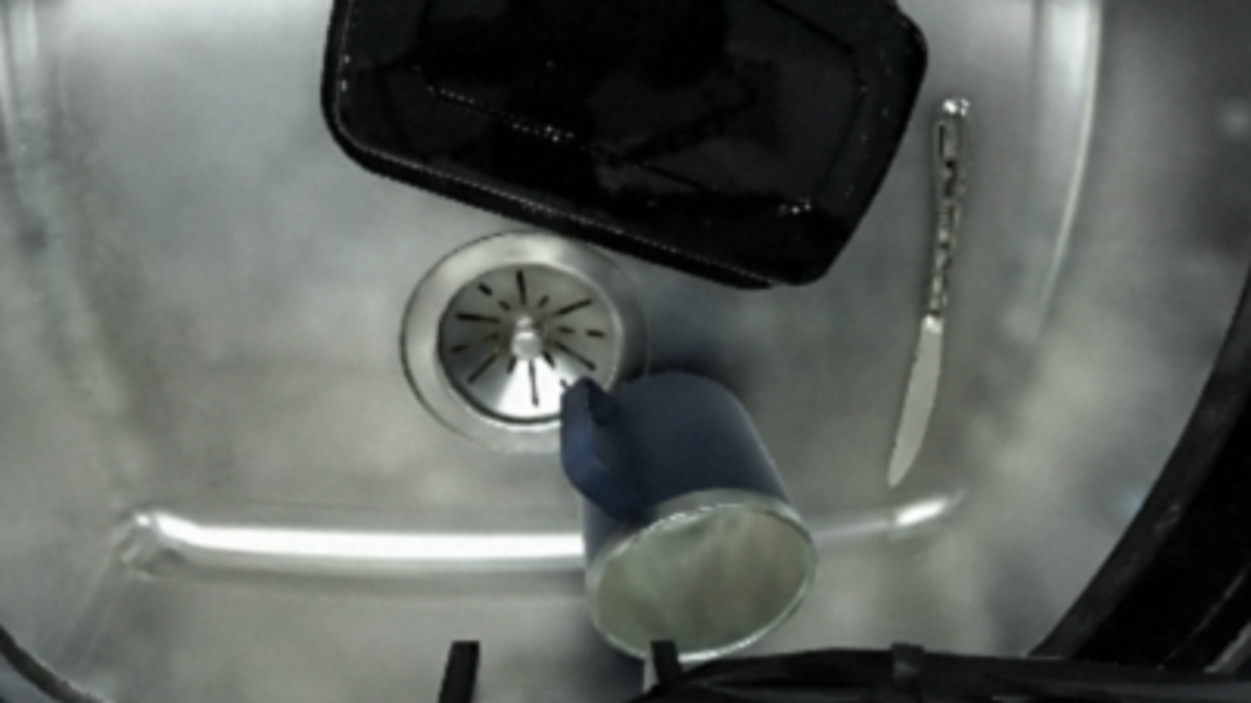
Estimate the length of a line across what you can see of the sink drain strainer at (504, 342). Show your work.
True span: about 8.3 cm
Edges: (438, 342), (612, 342)
Apparent span = 612 - 438 = 174 px
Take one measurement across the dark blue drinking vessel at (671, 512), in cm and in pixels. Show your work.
True span: about 7.9 cm
Edges: (582, 530), (786, 491)
Apparent span = sqrt((786 - 582)^2 + (530 - 491)^2) = 208 px
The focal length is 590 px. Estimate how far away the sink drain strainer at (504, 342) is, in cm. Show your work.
Depth = focal length * true span / apparent span = 590 * 8.3 / 174 = 28.1 cm
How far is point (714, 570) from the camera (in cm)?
26.2
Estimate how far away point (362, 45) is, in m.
0.149
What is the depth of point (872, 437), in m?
0.297
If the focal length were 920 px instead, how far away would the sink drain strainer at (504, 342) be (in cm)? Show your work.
Depth = focal length * true span / apparent span = 920 * 8.3 / 174 = 43.9 cm
